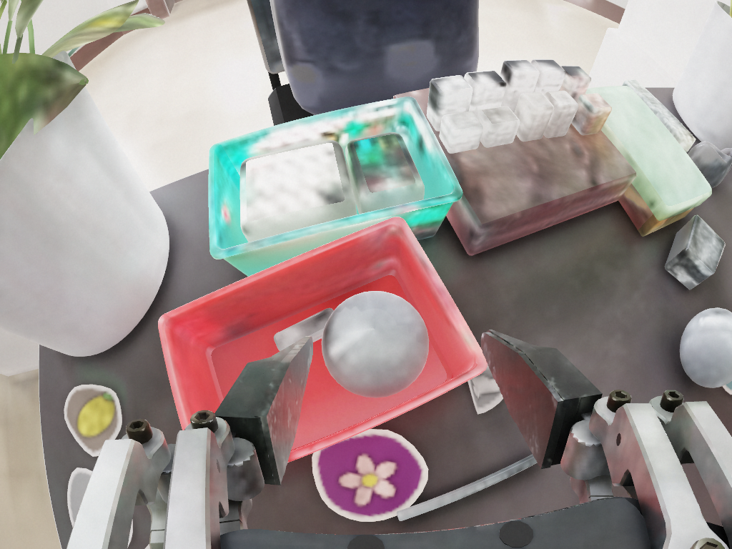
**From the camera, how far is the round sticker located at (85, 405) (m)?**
0.202

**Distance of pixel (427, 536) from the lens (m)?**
0.037

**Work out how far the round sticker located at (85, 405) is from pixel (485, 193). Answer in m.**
0.315

